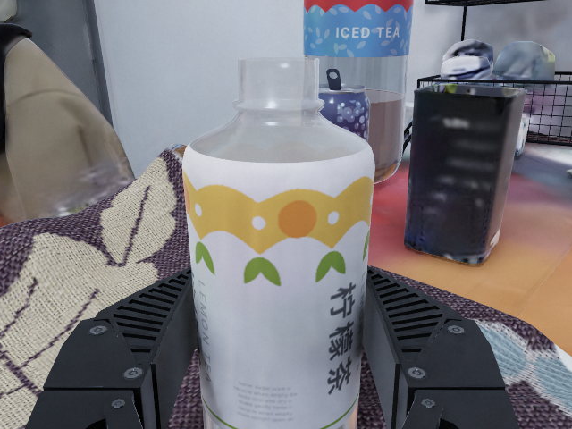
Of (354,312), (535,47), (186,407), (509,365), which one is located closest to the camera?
(354,312)

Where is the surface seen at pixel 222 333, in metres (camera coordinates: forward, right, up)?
(0.154, -0.020, -0.039)

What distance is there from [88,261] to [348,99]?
247mm

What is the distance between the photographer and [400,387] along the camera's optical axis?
124 millimetres

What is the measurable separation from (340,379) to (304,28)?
1.348 feet

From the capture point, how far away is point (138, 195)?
1.306 feet

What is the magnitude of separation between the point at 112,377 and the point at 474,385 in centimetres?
9.0

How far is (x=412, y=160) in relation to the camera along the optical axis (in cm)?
35.8

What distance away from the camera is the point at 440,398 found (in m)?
0.11

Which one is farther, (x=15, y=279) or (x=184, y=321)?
(x=15, y=279)

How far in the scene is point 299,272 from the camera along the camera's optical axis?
0.460 feet

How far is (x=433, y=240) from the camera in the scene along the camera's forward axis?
366 mm

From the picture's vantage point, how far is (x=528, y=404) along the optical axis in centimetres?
22.3

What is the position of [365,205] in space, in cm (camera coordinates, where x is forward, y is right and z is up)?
(14.8, 2.5, 0.3)

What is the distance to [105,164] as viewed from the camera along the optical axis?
713 millimetres

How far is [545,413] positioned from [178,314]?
176mm

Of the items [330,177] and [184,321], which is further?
[184,321]
